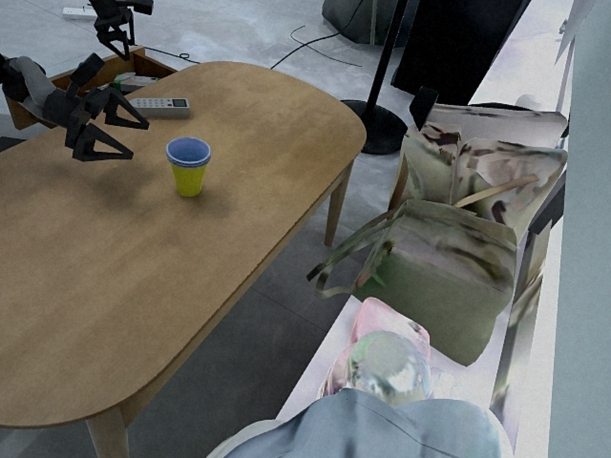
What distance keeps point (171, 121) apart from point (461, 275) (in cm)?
68.0

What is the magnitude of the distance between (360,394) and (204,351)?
74.1 centimetres

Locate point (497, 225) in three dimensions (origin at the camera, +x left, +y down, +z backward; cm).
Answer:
(-29.6, -0.5, -66.6)

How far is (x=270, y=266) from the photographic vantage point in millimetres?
1291

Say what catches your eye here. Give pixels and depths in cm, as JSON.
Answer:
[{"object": "olive green bag", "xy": [470, 273], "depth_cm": 60.9}, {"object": "white remote control", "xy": [158, 110], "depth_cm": 93.1}]

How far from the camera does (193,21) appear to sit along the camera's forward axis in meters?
2.413

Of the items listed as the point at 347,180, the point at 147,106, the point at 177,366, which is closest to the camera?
the point at 177,366

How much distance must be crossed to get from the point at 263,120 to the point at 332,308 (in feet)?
1.819

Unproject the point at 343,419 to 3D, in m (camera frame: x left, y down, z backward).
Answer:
(-0.033, 0.165, -0.374)

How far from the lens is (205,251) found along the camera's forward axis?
2.323 ft

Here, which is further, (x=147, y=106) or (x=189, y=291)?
(x=147, y=106)

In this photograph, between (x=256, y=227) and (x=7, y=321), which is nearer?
(x=7, y=321)

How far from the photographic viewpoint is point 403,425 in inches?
15.31

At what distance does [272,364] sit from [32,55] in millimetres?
1720

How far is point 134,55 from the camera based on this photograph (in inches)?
48.30

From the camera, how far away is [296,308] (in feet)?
3.948

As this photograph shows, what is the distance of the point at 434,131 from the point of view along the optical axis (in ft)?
2.565

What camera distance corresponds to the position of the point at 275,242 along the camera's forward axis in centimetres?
75.1
